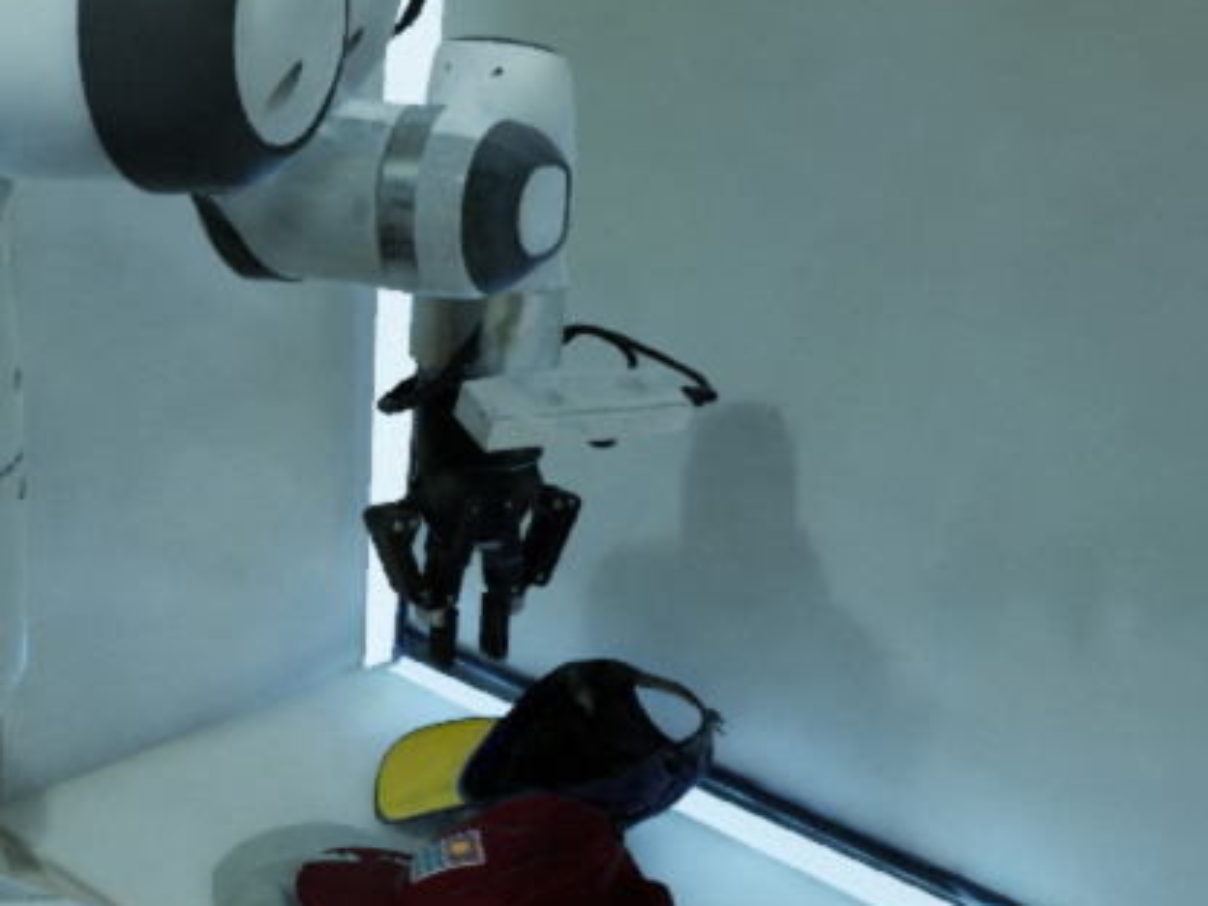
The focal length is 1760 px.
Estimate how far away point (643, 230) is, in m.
1.420
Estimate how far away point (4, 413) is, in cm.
48.5
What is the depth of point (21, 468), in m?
0.505
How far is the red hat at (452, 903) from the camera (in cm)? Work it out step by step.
Actual size ≈ 26.4 cm
Edges: (299, 903), (672, 903)
Apparent size = 672 − 299 = 373 px
Distance = focal length × actual size / apparent size = 1760 × 26.4 / 373 = 124.6 cm
